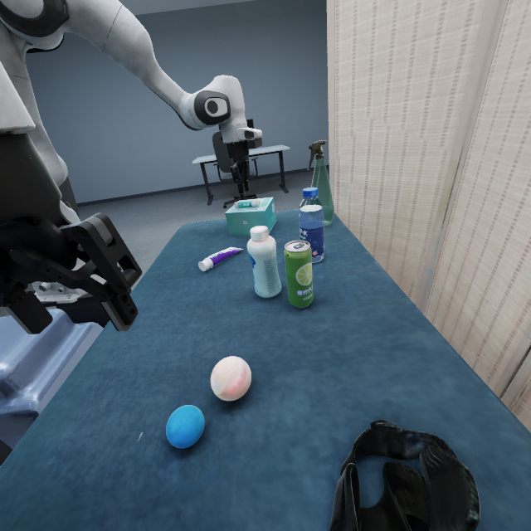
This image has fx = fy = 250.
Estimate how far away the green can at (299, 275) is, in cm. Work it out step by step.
Real span ≈ 14.7 cm
Endpoints: (296, 240), (302, 306)
Span in pixels = sqrt((302 - 296)^2 + (306 - 240)^2) = 66 px
Depth = focal length * real span / span in pixels = 250 * 14.7 / 66 = 55.7 cm
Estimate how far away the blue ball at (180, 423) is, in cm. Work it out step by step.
Real span ≈ 4.8 cm
Endpoints: (170, 415), (199, 437)
Span in pixels = sqrt((199 - 170)^2 + (437 - 415)^2) = 36 px
Depth = focal length * real span / span in pixels = 250 * 4.8 / 36 = 33.3 cm
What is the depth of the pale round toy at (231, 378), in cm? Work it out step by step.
Real span ≈ 6.1 cm
Endpoints: (210, 378), (251, 378)
Span in pixels = 251 - 210 = 41 px
Depth = focal length * real span / span in pixels = 250 * 6.1 / 41 = 37.2 cm
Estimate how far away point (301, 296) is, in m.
0.54
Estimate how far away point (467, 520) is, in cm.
20.6
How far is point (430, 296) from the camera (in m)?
1.04
